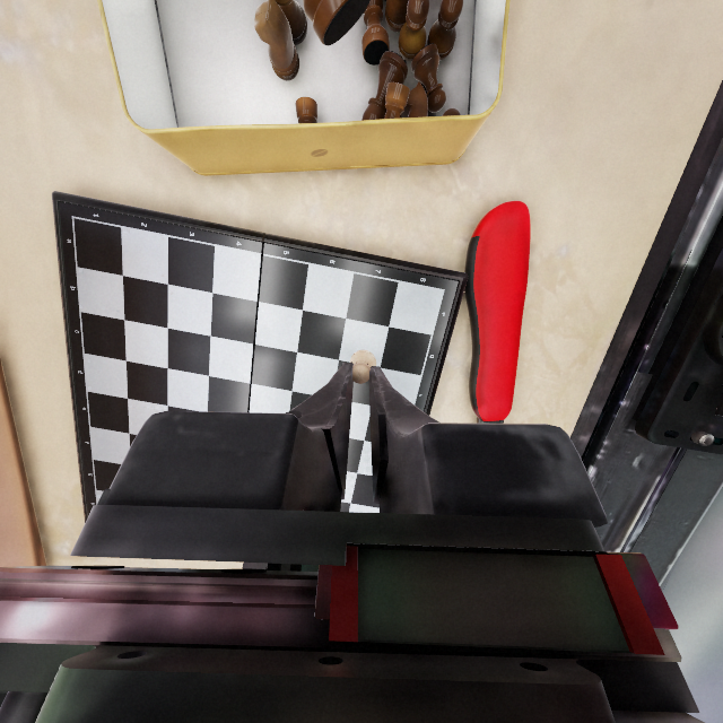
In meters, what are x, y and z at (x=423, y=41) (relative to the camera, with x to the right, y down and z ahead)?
(0.036, -0.186, 0.157)

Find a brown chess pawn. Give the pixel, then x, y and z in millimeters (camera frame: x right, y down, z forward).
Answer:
(429,59), at (39, -171, 154)

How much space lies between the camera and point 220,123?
0.580ft

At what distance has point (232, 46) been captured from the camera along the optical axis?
0.17 meters

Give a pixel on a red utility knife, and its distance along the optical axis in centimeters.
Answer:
(503, 306), 19.4 centimeters

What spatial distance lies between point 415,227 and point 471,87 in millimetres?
84

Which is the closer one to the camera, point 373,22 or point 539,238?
point 373,22

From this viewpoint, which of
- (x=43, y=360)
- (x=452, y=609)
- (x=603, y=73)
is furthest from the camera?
(x=43, y=360)

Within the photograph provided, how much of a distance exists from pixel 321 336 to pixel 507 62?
8.23 inches

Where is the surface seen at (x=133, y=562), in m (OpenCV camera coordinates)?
(-0.238, 0.210, 0.283)

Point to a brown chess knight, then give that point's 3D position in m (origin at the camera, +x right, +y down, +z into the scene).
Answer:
(286, 59), at (-0.043, -0.172, 0.154)

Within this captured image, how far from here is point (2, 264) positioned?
8.14 inches

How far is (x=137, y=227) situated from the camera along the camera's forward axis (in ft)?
0.60

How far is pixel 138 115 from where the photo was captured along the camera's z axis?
0.478 ft

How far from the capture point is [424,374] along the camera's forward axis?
8.07 inches

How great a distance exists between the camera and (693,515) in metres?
0.24

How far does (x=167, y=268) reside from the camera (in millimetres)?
189

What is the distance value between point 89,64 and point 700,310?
17.22 inches

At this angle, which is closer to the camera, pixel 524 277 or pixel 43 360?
pixel 524 277

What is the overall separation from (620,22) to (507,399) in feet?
0.80
